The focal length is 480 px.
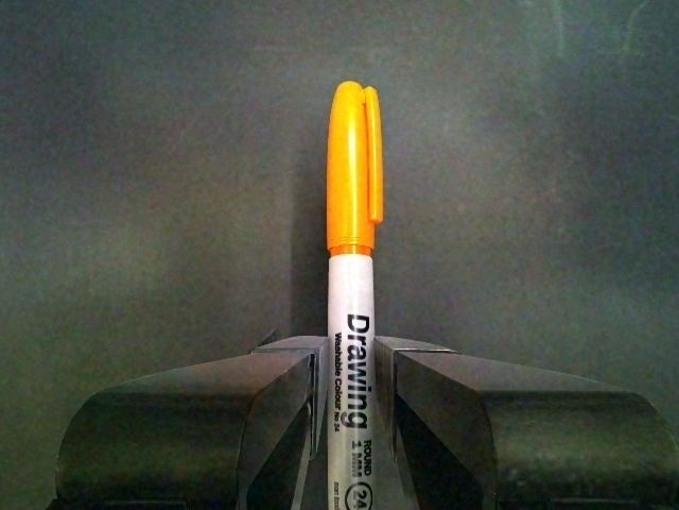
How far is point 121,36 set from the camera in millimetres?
191

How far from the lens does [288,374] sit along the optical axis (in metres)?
0.076

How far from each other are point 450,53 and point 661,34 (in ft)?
0.280

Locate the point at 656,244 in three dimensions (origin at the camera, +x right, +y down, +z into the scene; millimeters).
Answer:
(113, -4, 171)

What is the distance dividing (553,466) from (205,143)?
16.3cm

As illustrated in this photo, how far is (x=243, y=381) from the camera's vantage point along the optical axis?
0.211ft

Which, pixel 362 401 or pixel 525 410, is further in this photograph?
pixel 362 401

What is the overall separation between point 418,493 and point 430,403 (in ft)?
0.074

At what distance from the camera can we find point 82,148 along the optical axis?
0.180 meters

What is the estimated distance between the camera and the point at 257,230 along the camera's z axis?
0.173 meters

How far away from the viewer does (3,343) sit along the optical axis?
6.43 inches

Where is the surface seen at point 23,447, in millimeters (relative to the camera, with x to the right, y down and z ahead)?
(-103, 63, 155)

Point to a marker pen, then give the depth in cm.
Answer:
(346, 445), 11.3 cm

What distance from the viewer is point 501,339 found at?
16.3 centimetres

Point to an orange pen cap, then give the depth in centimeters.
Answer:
[355, 208], 12.6 centimeters

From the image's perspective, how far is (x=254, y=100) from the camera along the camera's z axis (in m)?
0.185

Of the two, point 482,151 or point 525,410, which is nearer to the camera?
point 525,410

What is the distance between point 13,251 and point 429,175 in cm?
15.3
